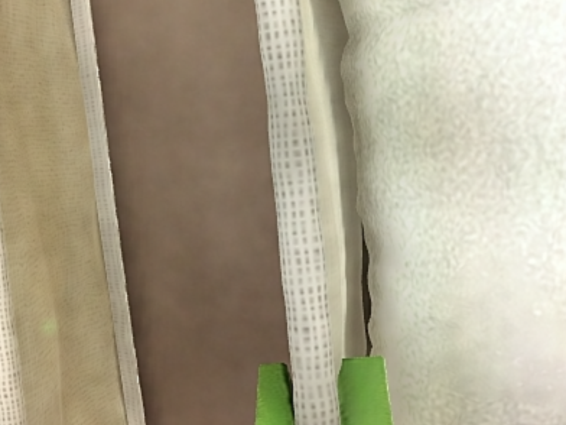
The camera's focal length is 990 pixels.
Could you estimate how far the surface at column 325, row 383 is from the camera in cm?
The surface at column 325, row 383 sits about 13.8 centimeters away.

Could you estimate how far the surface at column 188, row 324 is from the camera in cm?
The surface at column 188, row 324 sits about 35.7 centimeters away.

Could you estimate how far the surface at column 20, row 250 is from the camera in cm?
The surface at column 20, row 250 sits about 23.1 centimeters away.

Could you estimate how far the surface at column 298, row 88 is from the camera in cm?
The surface at column 298, row 88 sits about 13.5 centimeters away.

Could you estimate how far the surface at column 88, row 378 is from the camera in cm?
The surface at column 88, row 378 sits about 30.1 centimeters away.

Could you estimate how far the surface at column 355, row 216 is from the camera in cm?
The surface at column 355, row 216 sits about 24.8 centimeters away.

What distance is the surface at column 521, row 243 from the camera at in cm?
That's 18.8 centimeters.

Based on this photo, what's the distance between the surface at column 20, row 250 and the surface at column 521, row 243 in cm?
Around 11.4 centimeters.

